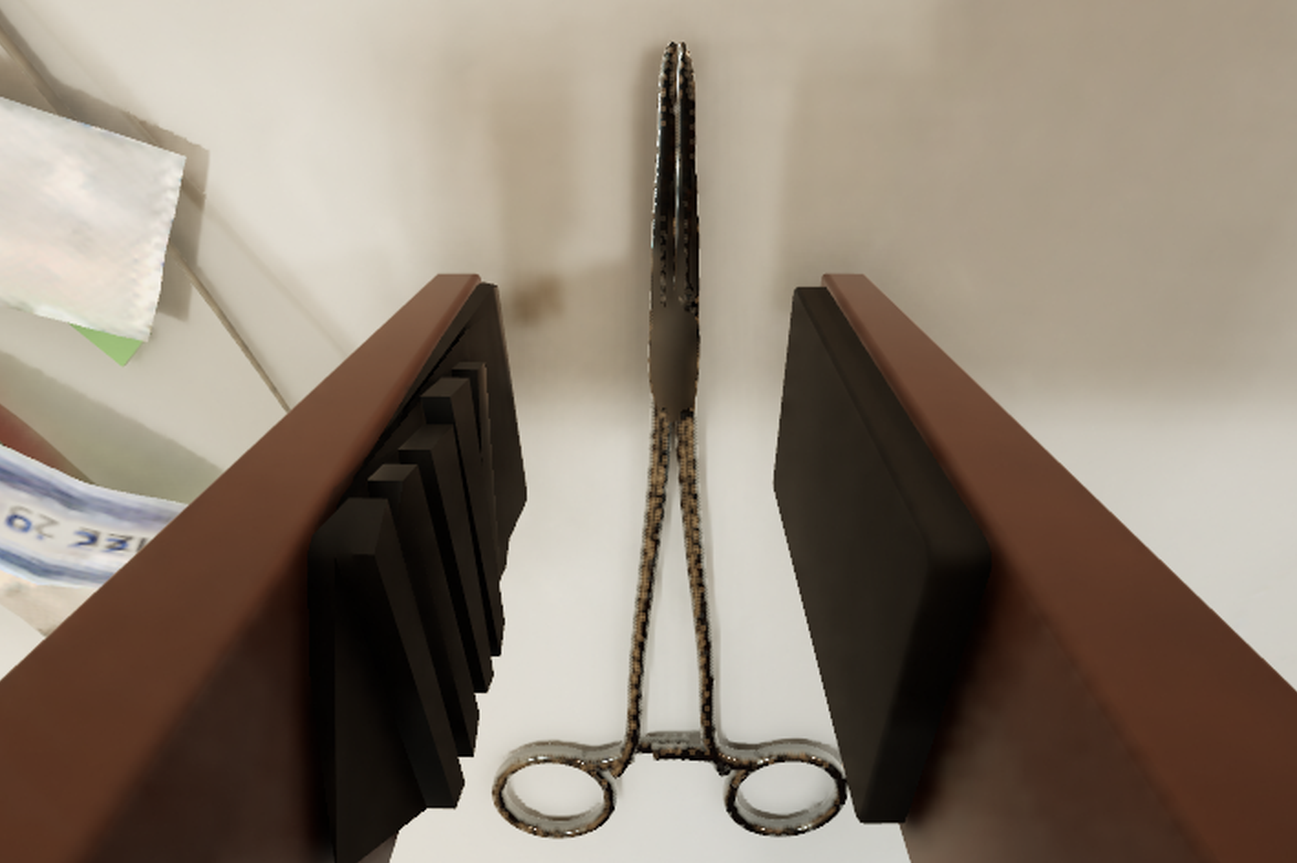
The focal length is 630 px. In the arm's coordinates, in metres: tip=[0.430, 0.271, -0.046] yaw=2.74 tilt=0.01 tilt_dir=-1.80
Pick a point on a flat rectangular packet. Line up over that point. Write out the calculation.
Flat rectangular packet: pixel (39, 185)
Where the gripper would land: (653, 324)
Offset right in the image: about -0.071 m
Offset up in the image: about 0.018 m
Image right, in the arm's axes = (cos(yaw), sin(yaw)) = (cos(2.74), sin(2.74)) = (-0.920, 0.391)
Image up, in the arm's axes = (-sin(yaw), cos(yaw)) = (-0.391, -0.920)
Move = offset right * image right + offset up * image up = -0.071 * (-0.920, 0.391) + 0.018 * (-0.391, -0.920) = (0.058, -0.044) m
New position = tip + move = (0.430, 0.271) + (0.058, -0.044) = (0.488, 0.227) m
Distance to move = sqrt(0.058^2 + (-0.044)^2) = 0.073 m
Lined up to begin with (within 0.02 m)? 0.073 >= 0.02, so no
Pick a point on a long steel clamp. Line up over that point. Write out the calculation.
Long steel clamp: pixel (679, 203)
Where the gripper would land: (653, 324)
Offset right in the image: about 0.003 m
Offset up in the image: about 0.016 m
Image right, in the arm's axes = (cos(yaw), sin(yaw)) = (cos(2.74), sin(2.74)) = (-0.920, 0.391)
Image up, in the arm's axes = (-sin(yaw), cos(yaw)) = (-0.391, -0.920)
Move = offset right * image right + offset up * image up = 0.003 * (-0.920, 0.391) + 0.016 * (-0.391, -0.920) = (-0.009, -0.014) m
New position = tip + move = (0.430, 0.271) + (-0.009, -0.014) = (0.421, 0.257) m
Distance to move = sqrt((-0.009)^2 + (-0.014)^2) = 0.017 m
Lined up to begin with (within 0.02 m)? 0.017 < 0.02, so yes
